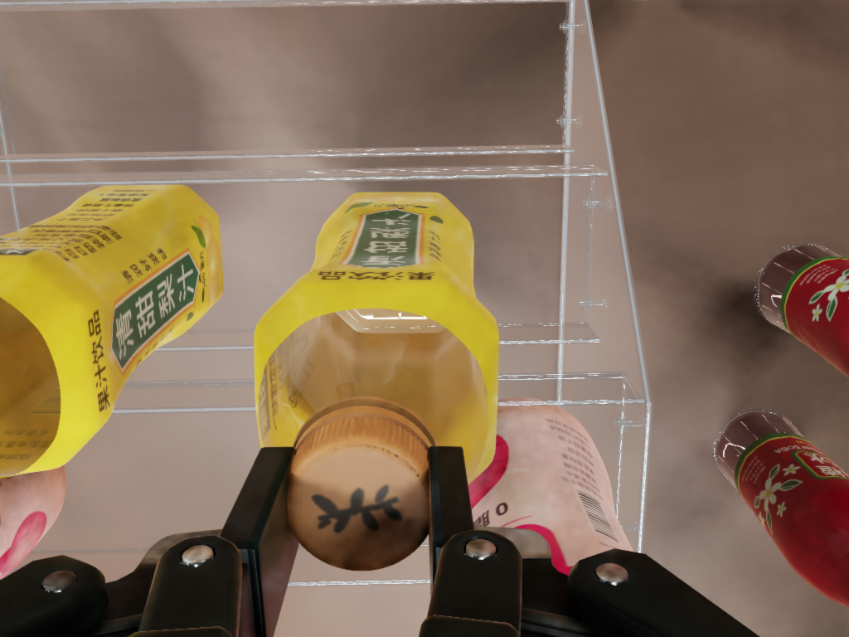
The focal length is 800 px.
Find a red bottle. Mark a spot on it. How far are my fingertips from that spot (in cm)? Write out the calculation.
Where the fingertips would meet: at (363, 493), depth ≈ 16.4 cm
Red bottle: at (795, 491), depth ≈ 39.4 cm
Forward = object depth - fingertip depth = 39.4 - 16.4 = 23.0 cm
Right of the fingertips ≈ 19.4 cm
Down from the fingertips ≈ 4.9 cm
Total distance = √(forward² + right² + down²) = √(23.0² + 19.4² + 4.9²) = 30.5 cm
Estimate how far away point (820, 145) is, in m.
0.437
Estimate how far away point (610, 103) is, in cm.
43.0
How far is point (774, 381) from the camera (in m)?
0.476
